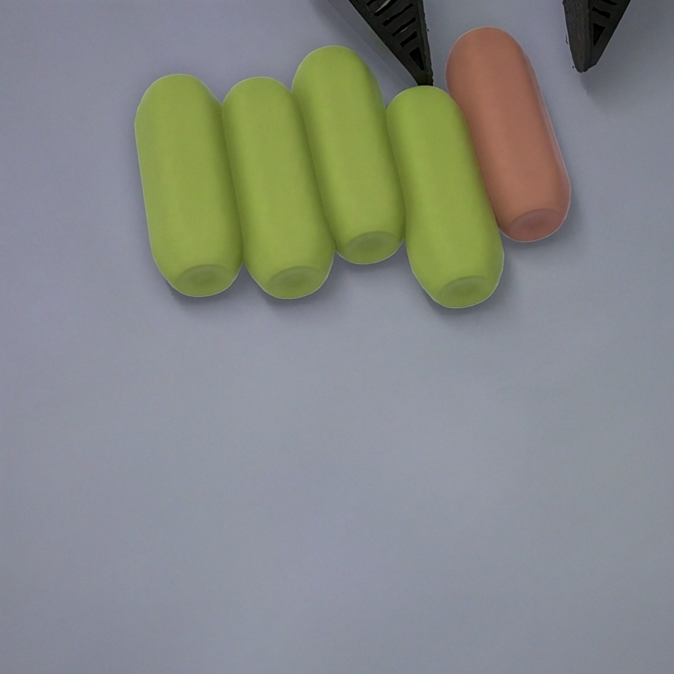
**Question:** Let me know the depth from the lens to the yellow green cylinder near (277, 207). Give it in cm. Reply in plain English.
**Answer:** It's about 46.5 cm away.

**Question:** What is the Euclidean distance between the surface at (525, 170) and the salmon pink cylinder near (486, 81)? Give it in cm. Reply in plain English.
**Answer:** It's about 2.6 cm.

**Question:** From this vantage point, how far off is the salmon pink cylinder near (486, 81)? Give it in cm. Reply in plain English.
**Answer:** Approximately 48.5 cm.

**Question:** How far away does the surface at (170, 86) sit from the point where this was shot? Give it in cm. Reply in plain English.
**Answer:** Somewhere near 48.2 cm.

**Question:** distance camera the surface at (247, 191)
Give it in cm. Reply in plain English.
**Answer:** About 47.0 cm.

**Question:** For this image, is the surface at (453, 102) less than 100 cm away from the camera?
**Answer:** Yes

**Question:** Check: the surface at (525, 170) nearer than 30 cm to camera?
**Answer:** No

